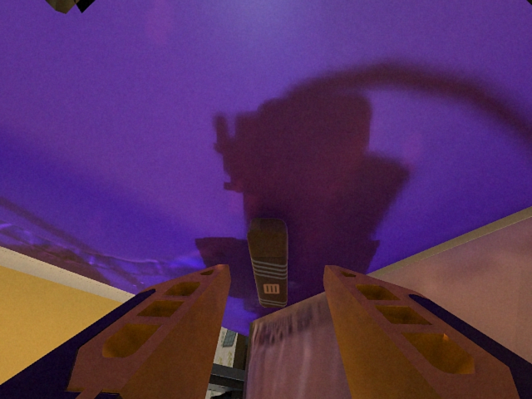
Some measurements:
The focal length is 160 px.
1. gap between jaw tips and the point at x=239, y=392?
34.9 centimeters
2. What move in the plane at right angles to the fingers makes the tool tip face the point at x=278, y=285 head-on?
right: 0.2 centimeters, down: 1.7 centimeters
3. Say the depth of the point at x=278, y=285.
10.3 centimeters
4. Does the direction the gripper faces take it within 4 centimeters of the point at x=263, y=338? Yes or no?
no
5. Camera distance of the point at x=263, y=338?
14.6 centimeters
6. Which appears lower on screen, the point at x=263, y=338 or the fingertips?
the point at x=263, y=338
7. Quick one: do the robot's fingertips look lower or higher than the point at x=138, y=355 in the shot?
higher
